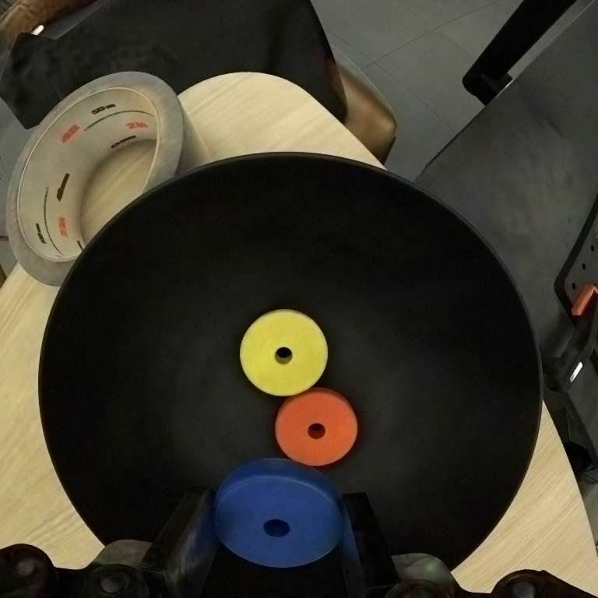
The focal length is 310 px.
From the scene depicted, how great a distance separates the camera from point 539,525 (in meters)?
0.14

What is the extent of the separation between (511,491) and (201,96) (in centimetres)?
23.4

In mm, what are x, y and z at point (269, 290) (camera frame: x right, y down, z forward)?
(-13, -4, 136)

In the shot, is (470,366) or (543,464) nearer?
(470,366)

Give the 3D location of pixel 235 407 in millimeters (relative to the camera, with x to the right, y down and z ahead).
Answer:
(-30, 51, 137)

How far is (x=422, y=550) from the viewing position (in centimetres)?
9.1

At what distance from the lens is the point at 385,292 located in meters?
0.13

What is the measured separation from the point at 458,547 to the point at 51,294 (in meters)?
0.23

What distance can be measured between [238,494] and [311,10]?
0.47 m

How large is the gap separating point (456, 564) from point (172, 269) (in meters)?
0.16

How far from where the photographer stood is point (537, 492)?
0.470 ft

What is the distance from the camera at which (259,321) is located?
12.5 centimetres

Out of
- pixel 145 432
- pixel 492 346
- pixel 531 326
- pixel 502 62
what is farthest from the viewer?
pixel 502 62

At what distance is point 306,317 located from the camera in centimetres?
12.6

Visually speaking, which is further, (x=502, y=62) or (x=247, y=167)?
(x=502, y=62)

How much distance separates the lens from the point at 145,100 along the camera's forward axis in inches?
3.66

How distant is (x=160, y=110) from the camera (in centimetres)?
9.3
